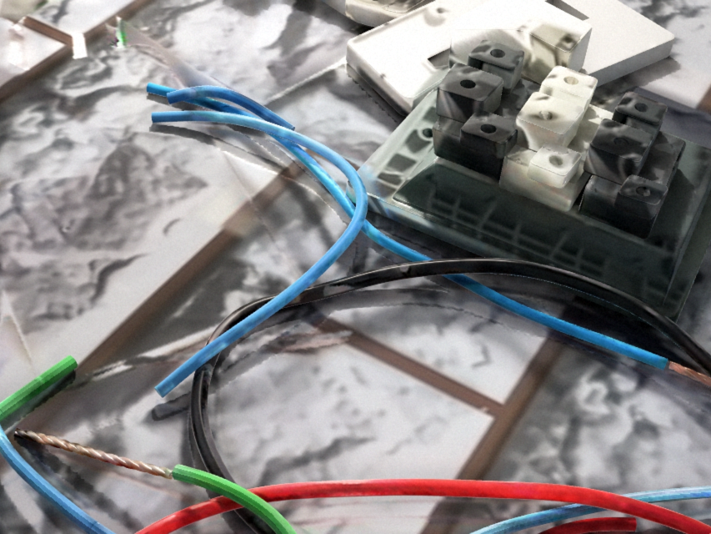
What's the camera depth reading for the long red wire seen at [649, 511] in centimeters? 25.3
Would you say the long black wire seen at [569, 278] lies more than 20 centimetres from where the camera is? yes
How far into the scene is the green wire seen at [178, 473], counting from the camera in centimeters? 24.6
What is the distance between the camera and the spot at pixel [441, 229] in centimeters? 32.0
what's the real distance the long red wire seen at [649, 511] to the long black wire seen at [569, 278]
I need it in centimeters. 7.0
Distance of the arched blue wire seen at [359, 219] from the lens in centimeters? 31.1
